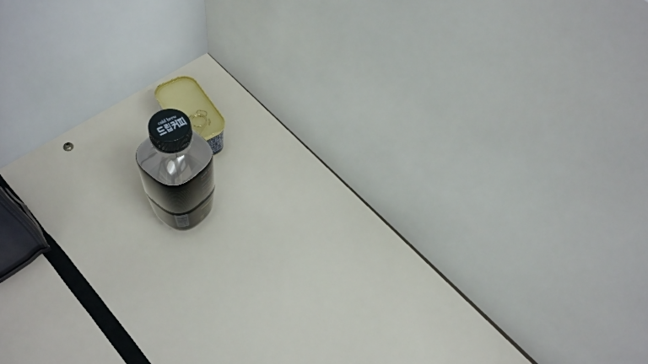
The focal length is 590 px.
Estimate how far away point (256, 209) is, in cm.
69.7
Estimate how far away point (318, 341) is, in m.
0.624
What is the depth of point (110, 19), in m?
0.648
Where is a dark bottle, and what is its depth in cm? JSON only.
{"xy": [168, 190], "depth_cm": 57.5}
